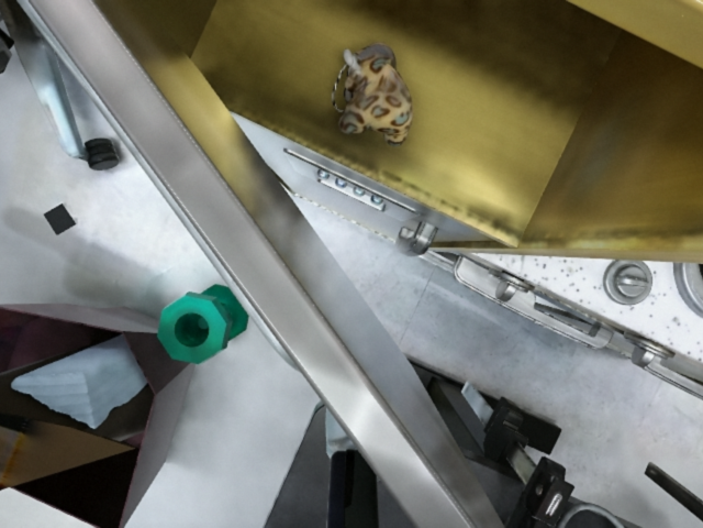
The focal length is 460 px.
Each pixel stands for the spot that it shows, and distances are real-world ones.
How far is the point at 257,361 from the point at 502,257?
72.7 cm

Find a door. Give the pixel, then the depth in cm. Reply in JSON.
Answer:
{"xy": [189, 178], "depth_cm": 7.7}

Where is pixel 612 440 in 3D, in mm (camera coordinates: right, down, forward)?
(626, 422, 1103)

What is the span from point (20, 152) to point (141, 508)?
0.864 metres

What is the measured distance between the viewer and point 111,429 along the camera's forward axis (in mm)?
734

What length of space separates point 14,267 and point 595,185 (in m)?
1.211

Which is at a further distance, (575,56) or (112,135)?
(112,135)

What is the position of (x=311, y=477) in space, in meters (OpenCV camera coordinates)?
(-0.032, 0.172, 0.373)

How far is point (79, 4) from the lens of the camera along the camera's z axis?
0.248ft

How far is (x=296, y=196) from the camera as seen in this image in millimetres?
1064

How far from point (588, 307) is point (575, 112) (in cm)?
26.8

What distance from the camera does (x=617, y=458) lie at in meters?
1.106

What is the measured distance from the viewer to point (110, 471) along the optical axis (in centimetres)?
96.4

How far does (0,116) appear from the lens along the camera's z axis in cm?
104.4

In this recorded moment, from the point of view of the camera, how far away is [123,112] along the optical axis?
0.077 meters

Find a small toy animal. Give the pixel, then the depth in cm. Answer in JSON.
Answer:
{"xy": [385, 111], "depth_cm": 27.8}

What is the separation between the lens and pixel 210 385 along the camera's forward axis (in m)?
1.080

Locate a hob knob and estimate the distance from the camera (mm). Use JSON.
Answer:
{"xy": [626, 278], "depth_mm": 491}

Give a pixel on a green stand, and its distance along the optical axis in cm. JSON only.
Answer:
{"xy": [204, 329], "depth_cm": 93.5}

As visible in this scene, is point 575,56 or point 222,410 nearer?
point 575,56

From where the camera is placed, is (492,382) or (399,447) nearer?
(399,447)
